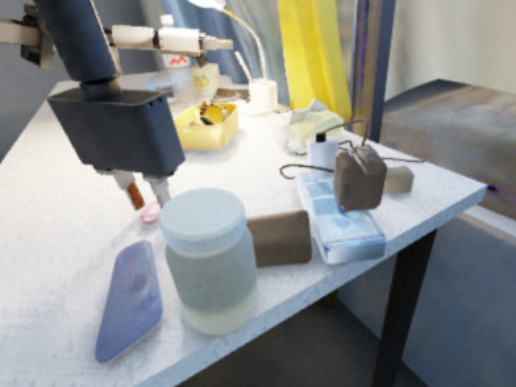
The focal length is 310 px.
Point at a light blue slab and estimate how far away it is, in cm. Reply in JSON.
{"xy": [319, 196], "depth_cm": 41.5}
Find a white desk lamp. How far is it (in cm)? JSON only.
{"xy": [267, 92], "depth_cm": 80.7}
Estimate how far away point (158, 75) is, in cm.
123.5
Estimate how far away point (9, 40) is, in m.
0.77
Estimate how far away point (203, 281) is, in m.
0.24
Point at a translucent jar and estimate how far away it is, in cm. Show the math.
Position in the image: (203, 291)
Edge pixels: (177, 293), (257, 276)
Size in the image = √((257 - 177)² + (293 - 276)²) = 82 px
Physical size ≈ 6.8 cm
Distance = focal length · physical size / size in the image = 310 · 6.8 / 82 = 25.7 cm
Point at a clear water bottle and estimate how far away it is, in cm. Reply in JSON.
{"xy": [177, 77], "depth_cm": 86.9}
